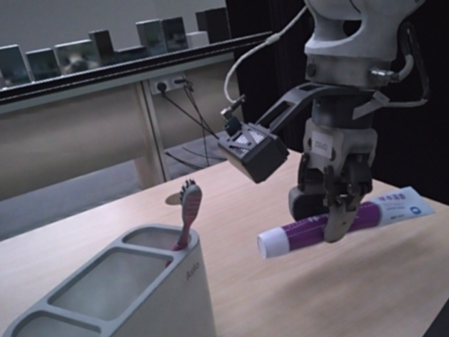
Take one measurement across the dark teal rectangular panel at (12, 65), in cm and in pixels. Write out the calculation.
Physical size ≈ 9.5 cm
Edges: (0, 70), (24, 61)
Size in the image = √((24 - 0)² + (70 - 61)²) = 26 px
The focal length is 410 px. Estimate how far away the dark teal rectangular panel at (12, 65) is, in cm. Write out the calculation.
Depth = focal length · physical size / size in the image = 410 · 9.5 / 26 = 149.8 cm
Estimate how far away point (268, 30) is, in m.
1.710
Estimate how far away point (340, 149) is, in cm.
36.8
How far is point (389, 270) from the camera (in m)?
0.431
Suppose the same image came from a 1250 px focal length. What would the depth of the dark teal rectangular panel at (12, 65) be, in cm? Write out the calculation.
Depth = focal length · physical size / size in the image = 1250 · 9.5 / 26 = 456.7 cm
